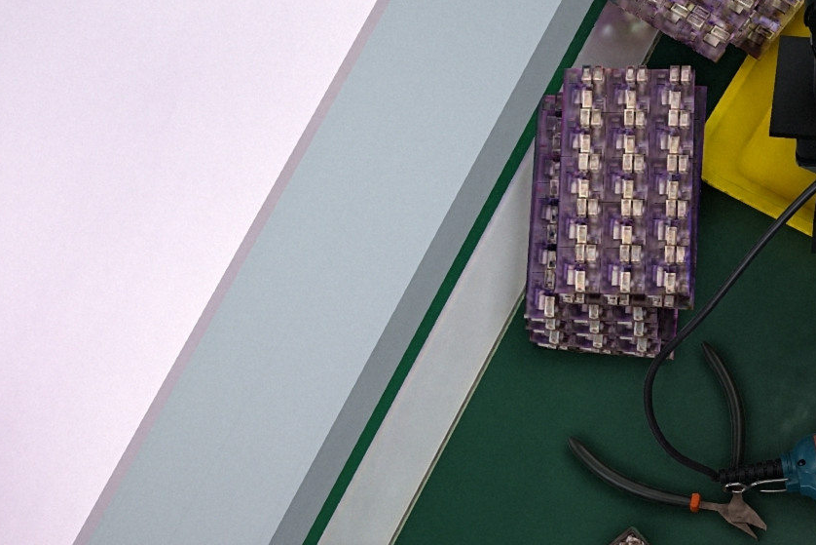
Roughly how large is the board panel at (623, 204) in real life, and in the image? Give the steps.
Actual size ≈ 14.2 cm
Endpoints: (622, 294), (627, 65)
Apparent size = √((627 − 622)² + (294 − 65)²) = 229 px
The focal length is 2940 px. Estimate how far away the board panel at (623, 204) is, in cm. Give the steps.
Distance from the camera = focal length × actual size / apparent size = 2940 × 14.2 / 229 = 182.3 cm
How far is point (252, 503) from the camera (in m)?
0.776
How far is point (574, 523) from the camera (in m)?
1.739
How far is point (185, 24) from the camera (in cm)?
136.0
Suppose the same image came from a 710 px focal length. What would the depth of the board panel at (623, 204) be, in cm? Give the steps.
Distance from the camera = focal length × actual size / apparent size = 710 × 14.2 / 229 = 44.0 cm
